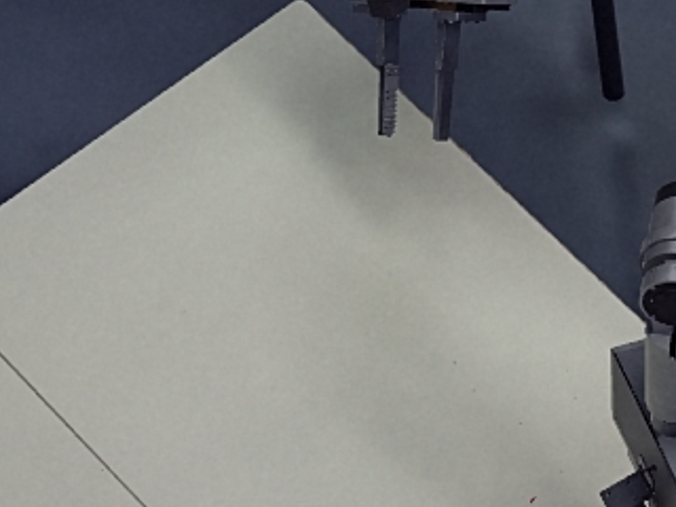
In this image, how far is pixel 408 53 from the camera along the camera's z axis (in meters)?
5.70

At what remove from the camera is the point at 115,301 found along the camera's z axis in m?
4.59

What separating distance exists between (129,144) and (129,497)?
35.2cm

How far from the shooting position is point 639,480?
13.867 ft

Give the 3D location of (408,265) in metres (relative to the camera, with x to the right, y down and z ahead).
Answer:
(0.056, 0.009, 4.579)

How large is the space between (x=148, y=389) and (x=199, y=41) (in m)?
1.25

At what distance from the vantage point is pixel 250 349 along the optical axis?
4.55 metres

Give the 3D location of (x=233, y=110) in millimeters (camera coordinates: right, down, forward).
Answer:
(-85, -116, 4698)

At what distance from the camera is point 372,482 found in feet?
14.61

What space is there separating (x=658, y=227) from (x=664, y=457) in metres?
0.18

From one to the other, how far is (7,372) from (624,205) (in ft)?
3.72

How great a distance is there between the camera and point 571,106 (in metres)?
5.63

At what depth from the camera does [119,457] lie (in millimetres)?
4496

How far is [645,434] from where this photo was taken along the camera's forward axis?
13.752 ft

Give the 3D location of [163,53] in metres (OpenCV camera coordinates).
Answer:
(-0.173, -0.198, 5.734)

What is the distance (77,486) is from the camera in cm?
448.3
